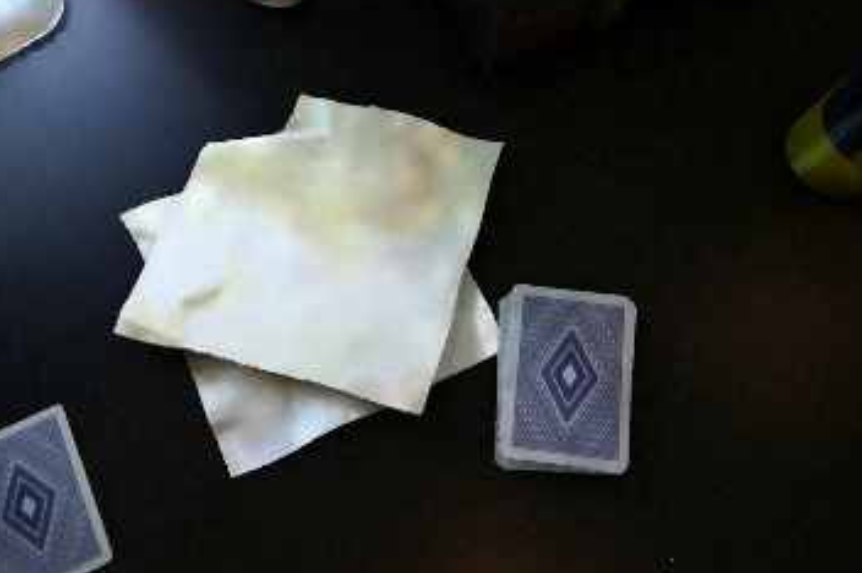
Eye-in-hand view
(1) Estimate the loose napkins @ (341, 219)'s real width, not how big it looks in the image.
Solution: My estimate is 16.7 centimeters.
